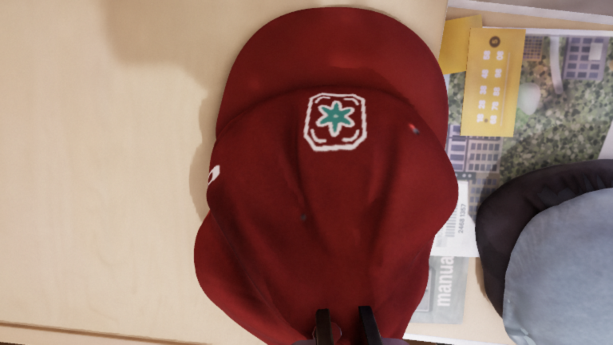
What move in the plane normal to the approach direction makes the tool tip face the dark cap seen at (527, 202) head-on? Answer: 18.0 centimetres to the right / 3.6 centimetres up
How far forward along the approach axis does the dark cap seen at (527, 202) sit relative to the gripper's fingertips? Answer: 11.5 centimetres
